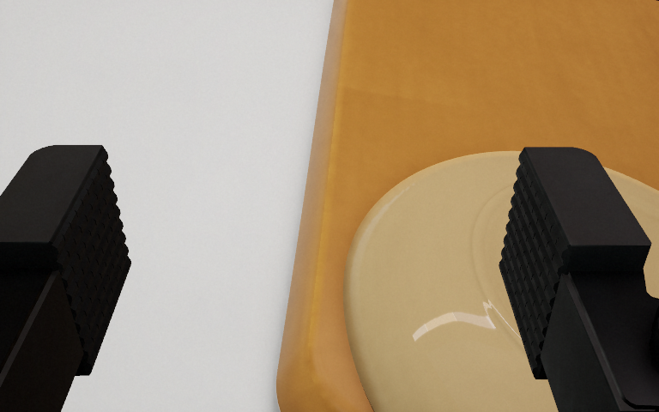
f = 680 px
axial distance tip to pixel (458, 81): 254 mm
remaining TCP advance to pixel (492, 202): 136 mm
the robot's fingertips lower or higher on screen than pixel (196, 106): Lower
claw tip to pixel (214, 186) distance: 207 mm
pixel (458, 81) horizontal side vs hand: Right
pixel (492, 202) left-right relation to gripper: Right
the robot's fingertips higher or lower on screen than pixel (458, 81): Lower
